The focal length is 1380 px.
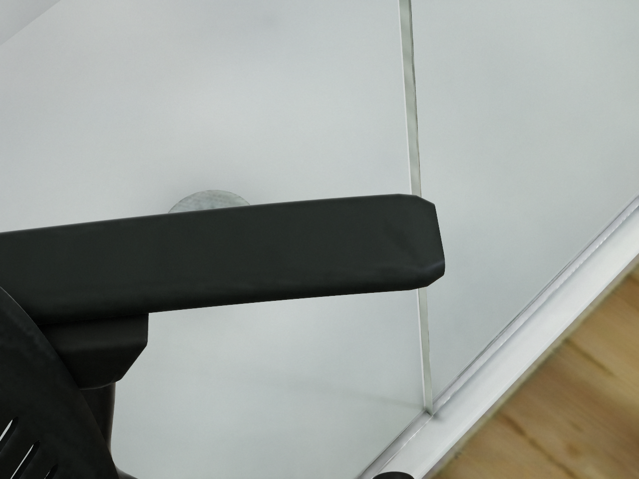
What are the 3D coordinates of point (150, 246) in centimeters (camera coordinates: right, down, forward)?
(-8.2, 0.3, 66.9)

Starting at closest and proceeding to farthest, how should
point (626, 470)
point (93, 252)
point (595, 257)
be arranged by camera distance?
point (93, 252)
point (626, 470)
point (595, 257)

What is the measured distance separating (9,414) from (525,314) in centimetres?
85.6

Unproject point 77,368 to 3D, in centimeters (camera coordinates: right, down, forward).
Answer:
(-11.8, 6.3, 66.9)

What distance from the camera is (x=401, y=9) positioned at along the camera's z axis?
35.11 inches

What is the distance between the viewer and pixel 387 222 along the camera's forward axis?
0.669 m

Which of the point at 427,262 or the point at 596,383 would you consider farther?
the point at 596,383

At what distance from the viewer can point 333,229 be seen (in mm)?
667

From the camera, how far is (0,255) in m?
0.679

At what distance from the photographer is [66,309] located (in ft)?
2.161

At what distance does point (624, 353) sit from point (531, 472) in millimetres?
165

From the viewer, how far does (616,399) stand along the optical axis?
4.511 feet

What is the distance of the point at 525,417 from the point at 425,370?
14.2 centimetres

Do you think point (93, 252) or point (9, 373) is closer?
point (9, 373)

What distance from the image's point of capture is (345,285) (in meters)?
0.654

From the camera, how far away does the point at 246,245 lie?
664 millimetres

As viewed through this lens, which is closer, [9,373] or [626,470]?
[9,373]

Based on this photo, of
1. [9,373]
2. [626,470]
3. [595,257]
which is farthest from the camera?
[595,257]

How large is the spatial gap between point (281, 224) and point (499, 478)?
2.419 ft

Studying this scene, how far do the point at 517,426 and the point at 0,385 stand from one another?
32.46 inches

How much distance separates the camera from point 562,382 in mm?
1391

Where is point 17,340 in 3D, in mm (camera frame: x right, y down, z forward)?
(-138, 46, 628)

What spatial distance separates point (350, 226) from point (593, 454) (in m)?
0.754
